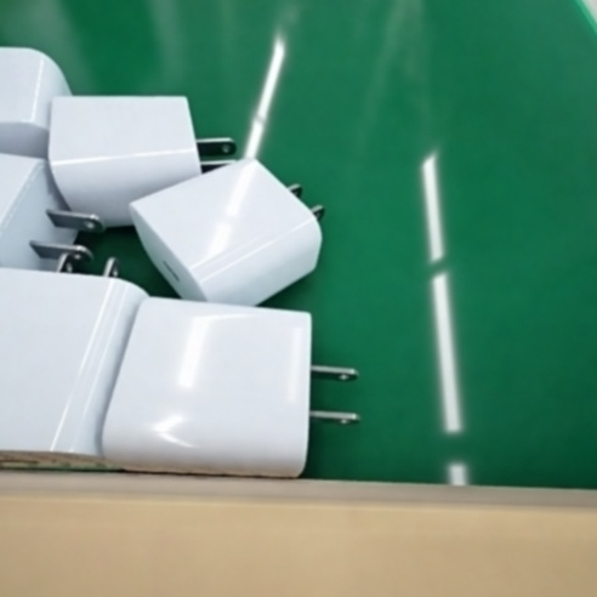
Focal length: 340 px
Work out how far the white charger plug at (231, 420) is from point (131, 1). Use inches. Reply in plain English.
Estimated: 10.5 inches.
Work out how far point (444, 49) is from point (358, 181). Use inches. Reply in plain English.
Estimated: 6.3 inches.
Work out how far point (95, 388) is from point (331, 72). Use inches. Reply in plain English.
Estimated: 8.5 inches.
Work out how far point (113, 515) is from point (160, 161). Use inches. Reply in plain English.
Estimated: 4.4 inches.
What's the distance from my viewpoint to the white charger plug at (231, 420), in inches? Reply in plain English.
I'd say 2.8 inches.
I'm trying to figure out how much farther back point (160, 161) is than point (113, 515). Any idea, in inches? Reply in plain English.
Point (160, 161) is 3.5 inches farther back.
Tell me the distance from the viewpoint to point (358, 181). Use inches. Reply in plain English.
About 6.5 inches from the camera.
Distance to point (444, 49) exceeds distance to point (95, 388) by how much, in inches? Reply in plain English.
Looks like 7.2 inches.
